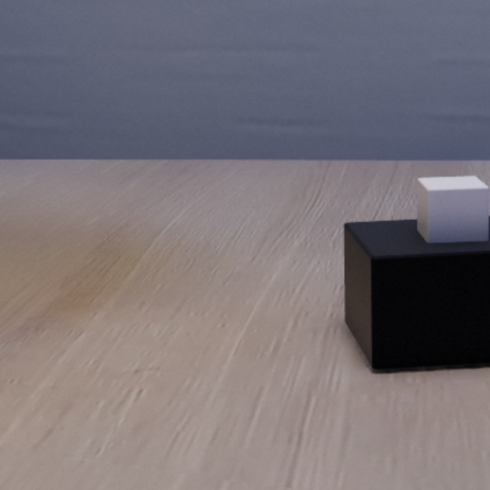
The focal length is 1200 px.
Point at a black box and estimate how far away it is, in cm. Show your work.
Pixel: (413, 296)
Edge pixels: (465, 241), (471, 363)
Size in pixels = √((471 - 465)² + (363 - 241)²) = 122 px
Real size ≈ 3.9 cm
Distance = focal length · real size / size in pixels = 1200 · 3.9 / 122 = 38.4 cm
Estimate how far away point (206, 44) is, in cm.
82.2
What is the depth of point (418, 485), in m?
0.30
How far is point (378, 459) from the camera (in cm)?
31.7
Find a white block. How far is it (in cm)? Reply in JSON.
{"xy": [450, 213], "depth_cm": 38.6}
